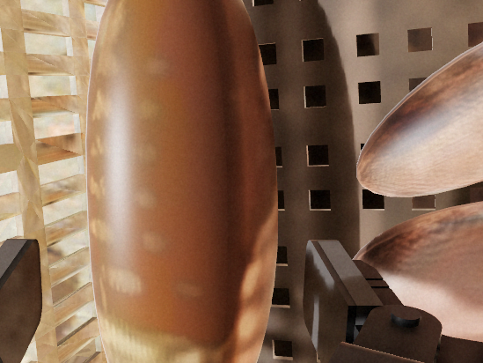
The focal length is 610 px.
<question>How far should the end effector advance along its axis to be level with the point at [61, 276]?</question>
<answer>About 0.058 meters</answer>
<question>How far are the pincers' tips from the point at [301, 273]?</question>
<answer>About 0.121 meters</answer>
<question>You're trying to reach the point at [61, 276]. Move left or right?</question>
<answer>Left</answer>
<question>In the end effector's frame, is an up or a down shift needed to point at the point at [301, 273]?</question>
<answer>Down</answer>
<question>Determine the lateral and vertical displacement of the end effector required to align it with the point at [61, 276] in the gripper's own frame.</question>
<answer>0.040 meters left, then 0.026 meters down</answer>
